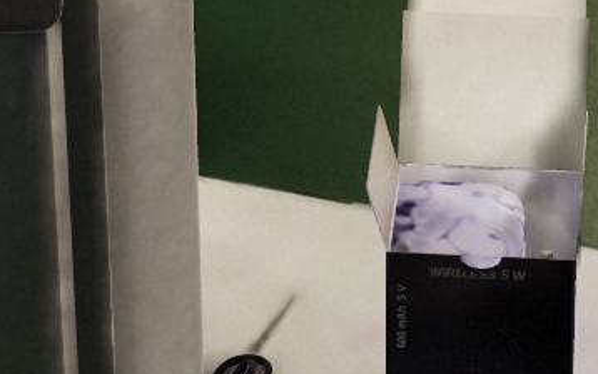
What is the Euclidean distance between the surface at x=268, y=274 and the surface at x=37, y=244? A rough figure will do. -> 26 inches
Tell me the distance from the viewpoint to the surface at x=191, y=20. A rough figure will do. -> 47 inches
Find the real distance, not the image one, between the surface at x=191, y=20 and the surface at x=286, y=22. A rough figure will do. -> 27 inches
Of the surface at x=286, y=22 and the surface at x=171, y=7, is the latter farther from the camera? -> no
